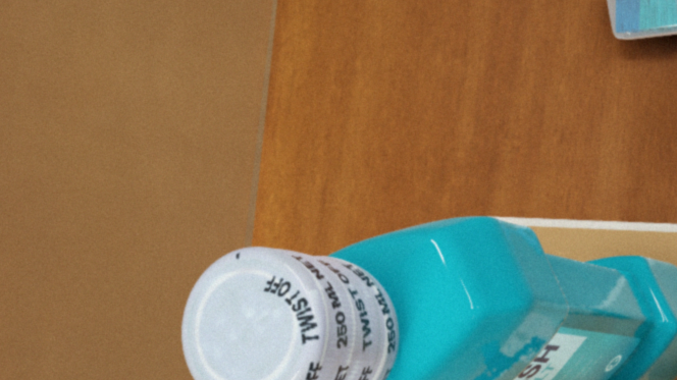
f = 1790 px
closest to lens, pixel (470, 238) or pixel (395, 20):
pixel (470, 238)
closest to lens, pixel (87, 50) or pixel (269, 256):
pixel (269, 256)
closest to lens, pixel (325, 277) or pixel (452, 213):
pixel (325, 277)
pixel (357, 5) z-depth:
660 millimeters
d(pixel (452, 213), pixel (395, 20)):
76 millimeters
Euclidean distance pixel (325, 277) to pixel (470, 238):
39 millimeters
